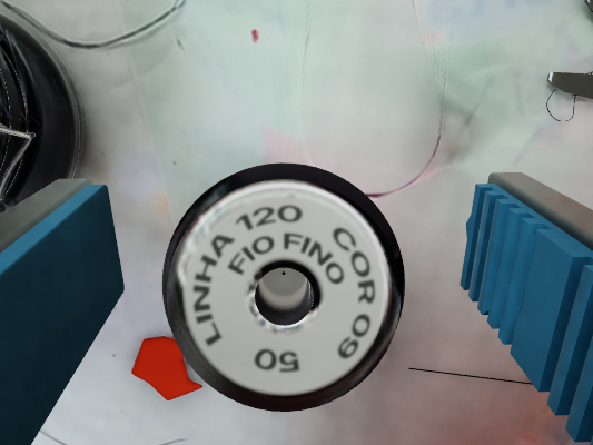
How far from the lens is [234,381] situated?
0.062 metres

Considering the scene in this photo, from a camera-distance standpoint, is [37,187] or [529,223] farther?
[37,187]

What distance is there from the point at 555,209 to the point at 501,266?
0.012m

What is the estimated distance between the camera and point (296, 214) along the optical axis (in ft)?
0.199

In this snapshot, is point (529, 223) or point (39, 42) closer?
point (529, 223)

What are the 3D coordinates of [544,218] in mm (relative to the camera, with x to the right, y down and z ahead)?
(35, -1, 64)

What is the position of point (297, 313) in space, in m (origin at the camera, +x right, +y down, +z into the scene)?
(0.000, 0.013, 0.066)

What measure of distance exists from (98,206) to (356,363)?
0.156 ft

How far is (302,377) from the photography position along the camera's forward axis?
0.203 feet

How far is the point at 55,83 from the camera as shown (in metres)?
0.158

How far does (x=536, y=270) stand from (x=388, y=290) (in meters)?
0.020

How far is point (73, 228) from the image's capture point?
0.065m

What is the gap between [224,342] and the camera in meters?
0.061

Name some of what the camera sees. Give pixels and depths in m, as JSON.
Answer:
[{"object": "red-orange scrap", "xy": [155, 365], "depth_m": 0.171}, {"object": "black thread spool", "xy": [259, 308], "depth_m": 0.063}]

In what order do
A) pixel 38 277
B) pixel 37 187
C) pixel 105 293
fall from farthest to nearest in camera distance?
pixel 37 187 > pixel 105 293 > pixel 38 277

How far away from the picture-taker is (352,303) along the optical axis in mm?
62

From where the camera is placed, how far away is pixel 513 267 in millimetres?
67
